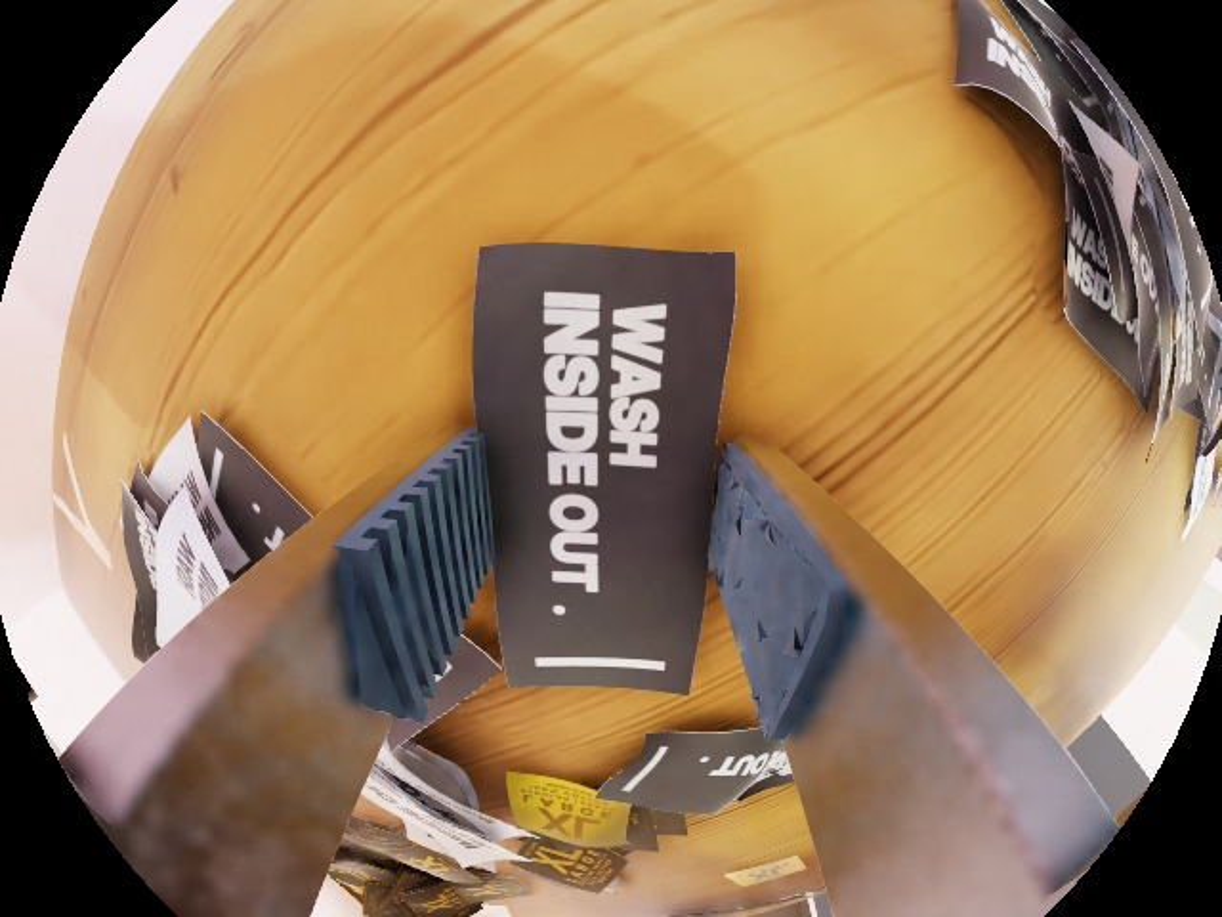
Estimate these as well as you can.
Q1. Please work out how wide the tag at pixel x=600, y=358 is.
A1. approximately 37 millimeters

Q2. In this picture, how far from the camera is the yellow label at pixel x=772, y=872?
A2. approximately 144 millimeters

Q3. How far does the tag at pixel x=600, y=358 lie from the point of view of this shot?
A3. approximately 65 millimeters

